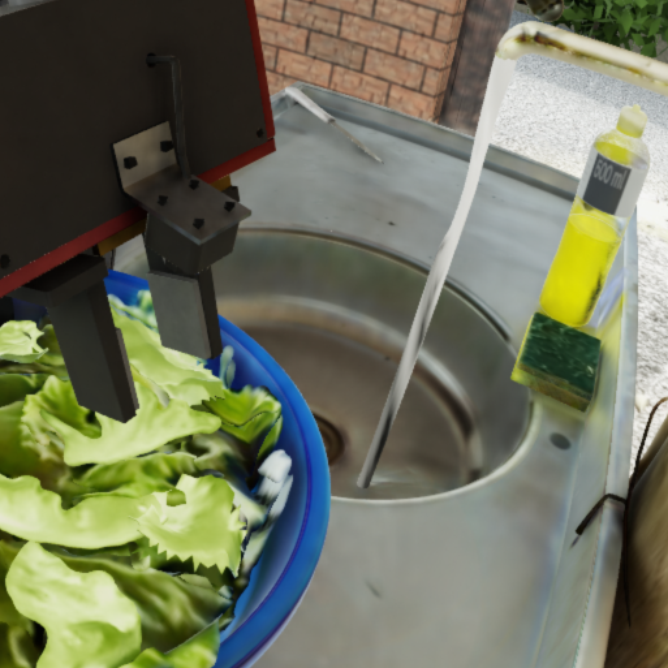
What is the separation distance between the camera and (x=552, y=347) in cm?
73.0

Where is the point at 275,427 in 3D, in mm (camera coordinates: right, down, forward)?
(-28, 45, 396)

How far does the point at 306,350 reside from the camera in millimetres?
851

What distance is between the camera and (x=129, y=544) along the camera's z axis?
314 mm

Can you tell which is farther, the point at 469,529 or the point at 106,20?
the point at 469,529

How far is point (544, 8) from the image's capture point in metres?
0.47

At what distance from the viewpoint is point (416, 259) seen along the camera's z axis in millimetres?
847

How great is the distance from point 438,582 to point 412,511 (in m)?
0.06

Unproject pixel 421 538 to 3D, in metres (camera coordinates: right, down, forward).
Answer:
(0.059, 0.130, 0.527)

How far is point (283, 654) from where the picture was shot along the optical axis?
0.43 meters

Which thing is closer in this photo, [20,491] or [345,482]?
[20,491]

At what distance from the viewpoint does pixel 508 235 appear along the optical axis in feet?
3.14

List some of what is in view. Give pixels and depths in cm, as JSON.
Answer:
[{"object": "green lettuce leaf", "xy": [181, 419], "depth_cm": 36.7}, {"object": "white tap", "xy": [546, 42], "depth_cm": 48.0}, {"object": "yellow dish soap bottle", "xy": [626, 159], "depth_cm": 70.9}]

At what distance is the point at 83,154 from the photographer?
0.837ft

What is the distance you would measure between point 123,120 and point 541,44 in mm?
312

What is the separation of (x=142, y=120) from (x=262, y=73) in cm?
6.8

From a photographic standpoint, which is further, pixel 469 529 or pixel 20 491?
pixel 469 529

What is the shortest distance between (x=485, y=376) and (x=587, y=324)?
5.17 inches
